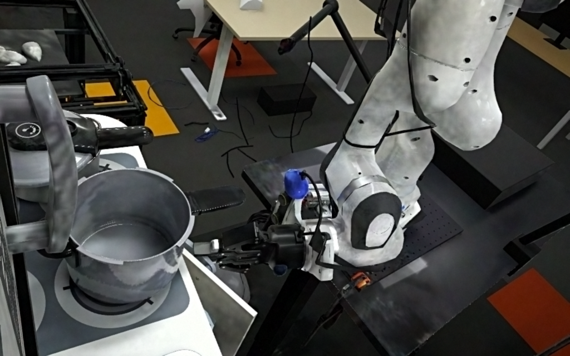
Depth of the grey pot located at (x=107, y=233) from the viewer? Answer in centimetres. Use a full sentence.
In camera coordinates, the grey pot located at (x=107, y=233) has a depth of 49.9 cm.
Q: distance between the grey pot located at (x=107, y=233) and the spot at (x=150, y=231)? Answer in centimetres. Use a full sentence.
The grey pot located at (x=107, y=233) and the spot at (x=150, y=231) sit about 4.8 cm from each other.
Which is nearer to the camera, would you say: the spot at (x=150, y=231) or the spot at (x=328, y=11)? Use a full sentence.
Of the spot at (x=150, y=231) and the spot at (x=328, y=11), the lower depth value goes to the spot at (x=150, y=231).
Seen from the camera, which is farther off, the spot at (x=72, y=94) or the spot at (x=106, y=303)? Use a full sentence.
Given the spot at (x=72, y=94) and the spot at (x=106, y=303), the farther one from the lens is the spot at (x=72, y=94).
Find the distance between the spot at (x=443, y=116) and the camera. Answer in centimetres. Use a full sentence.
Looking through the camera, the spot at (x=443, y=116) is about 79.4 cm away.
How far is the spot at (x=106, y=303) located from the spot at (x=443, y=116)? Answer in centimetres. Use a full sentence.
The segment joining the spot at (x=106, y=303) and the spot at (x=443, y=116) has a length of 64.5 cm.
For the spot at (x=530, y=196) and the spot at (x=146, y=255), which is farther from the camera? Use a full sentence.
Of the spot at (x=530, y=196) and the spot at (x=146, y=255), the more distant from the viewpoint is the spot at (x=530, y=196).
